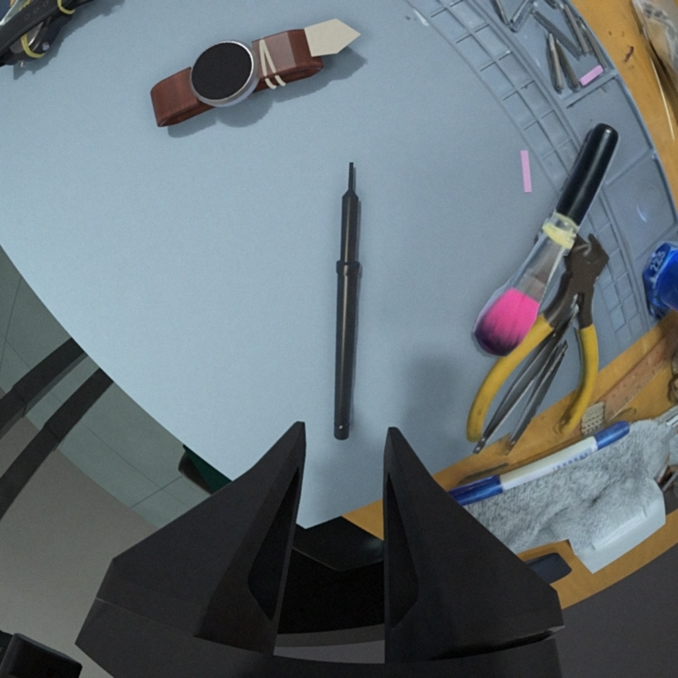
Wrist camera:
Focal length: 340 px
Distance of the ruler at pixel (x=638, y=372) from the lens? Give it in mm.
157 millimeters
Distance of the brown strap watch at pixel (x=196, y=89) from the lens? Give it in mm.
94 millimeters
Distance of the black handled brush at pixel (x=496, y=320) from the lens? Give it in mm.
129 millimeters
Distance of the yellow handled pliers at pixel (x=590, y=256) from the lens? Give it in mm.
122 millimeters
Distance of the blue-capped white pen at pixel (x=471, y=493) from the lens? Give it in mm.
195 millimeters
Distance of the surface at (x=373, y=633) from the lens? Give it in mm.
1331 millimeters
